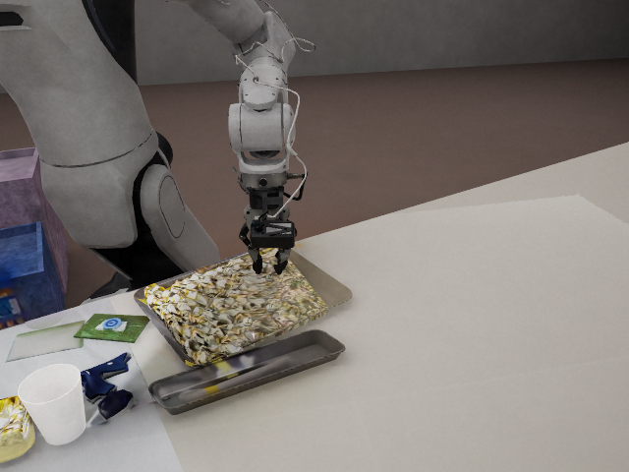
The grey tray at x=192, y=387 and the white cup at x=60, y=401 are 17.2 cm apart.
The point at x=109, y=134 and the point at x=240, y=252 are 160.2 cm apart.
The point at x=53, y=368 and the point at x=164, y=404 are 14.6 cm apart.
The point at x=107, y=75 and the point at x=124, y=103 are 6.6 cm apart.
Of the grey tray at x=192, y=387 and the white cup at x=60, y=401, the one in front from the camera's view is the white cup.
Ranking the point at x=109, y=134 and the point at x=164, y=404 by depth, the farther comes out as the point at x=109, y=134.
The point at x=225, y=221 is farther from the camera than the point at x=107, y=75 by 194.0 cm.
